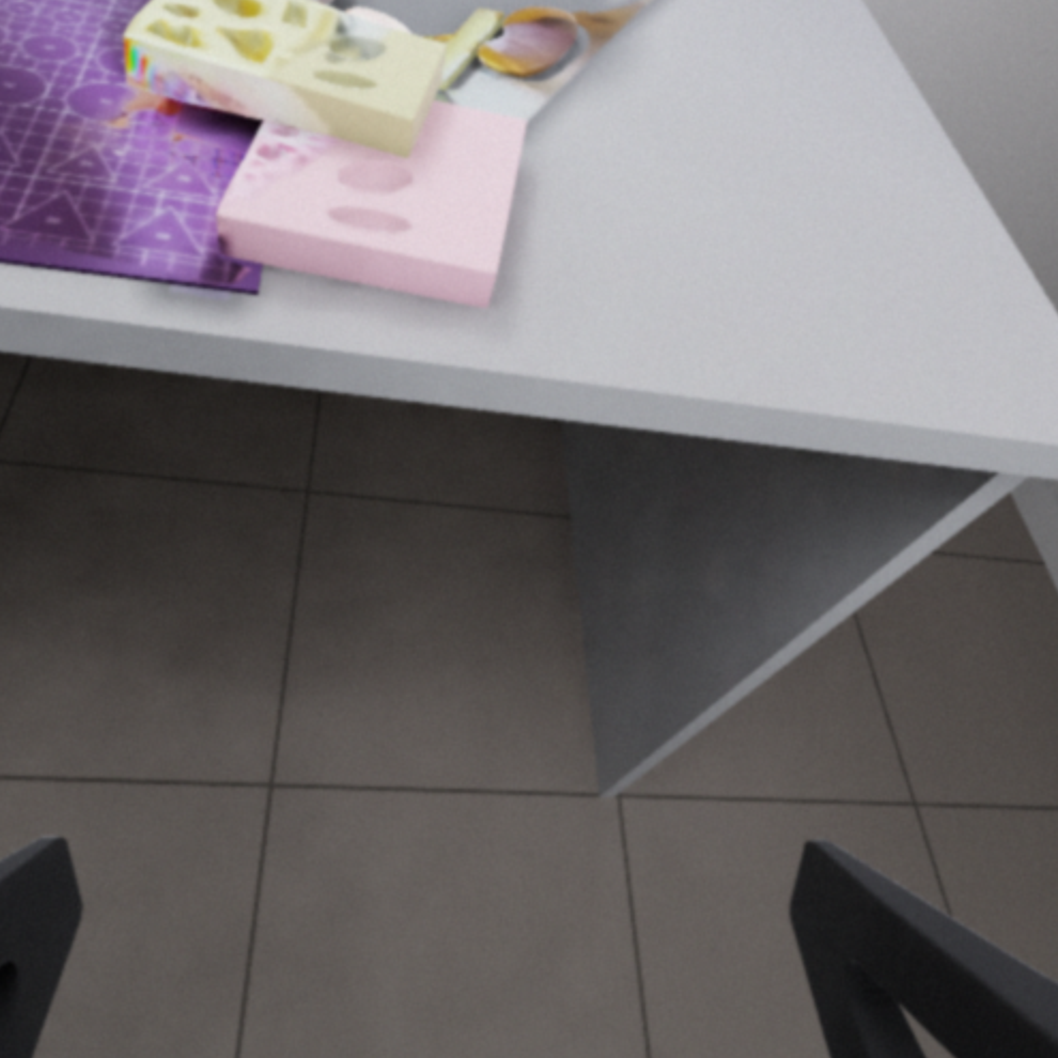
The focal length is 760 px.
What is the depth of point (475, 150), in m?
0.36
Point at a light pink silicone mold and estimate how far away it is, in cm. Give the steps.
Position in the image: (447, 223)
Edge pixels: (241, 161), (508, 213)
Size in pixels = √((508 − 241)² + (213 − 161)²) = 272 px
Actual size ≈ 11.7 cm
Depth = focal length × actual size / size in pixels = 760 × 11.7 / 272 = 32.7 cm
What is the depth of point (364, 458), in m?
1.22
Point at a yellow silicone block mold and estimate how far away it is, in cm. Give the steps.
Position in the image: (298, 45)
Edge pixels: (134, 16), (433, 102)
Size in pixels = √((433 − 134)² + (102 − 16)²) = 311 px
Actual size ≈ 13.2 cm
Depth = focal length × actual size / size in pixels = 760 × 13.2 / 311 = 32.3 cm
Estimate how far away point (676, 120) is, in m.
0.46
